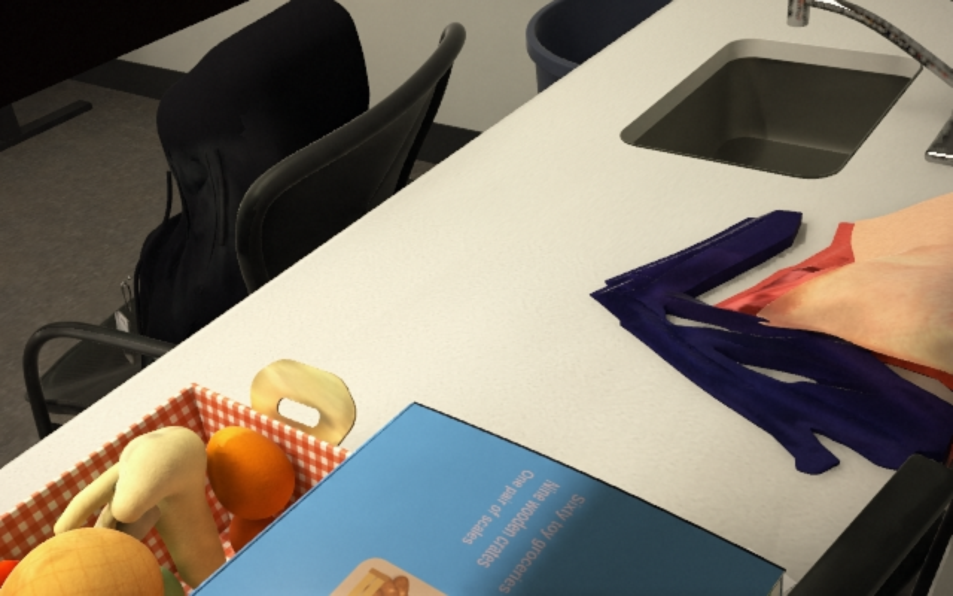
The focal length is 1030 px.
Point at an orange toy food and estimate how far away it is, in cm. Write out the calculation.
Position in the image: (265, 471)
Edges: (211, 437), (282, 508)
Span in pixels = √((282 − 211)² + (508 − 437)²) = 100 px
Real span ≈ 6.0 cm
Distance = focal length × real span ÷ span in pixels = 1030 × 6.0 ÷ 100 = 61.8 cm
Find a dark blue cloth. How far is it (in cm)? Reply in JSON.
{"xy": [858, 391], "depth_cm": 75.3}
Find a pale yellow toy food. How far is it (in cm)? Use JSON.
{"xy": [155, 477], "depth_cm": 55.2}
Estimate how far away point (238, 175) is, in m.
1.179
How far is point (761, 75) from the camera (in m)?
1.405
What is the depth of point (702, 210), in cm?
100.5
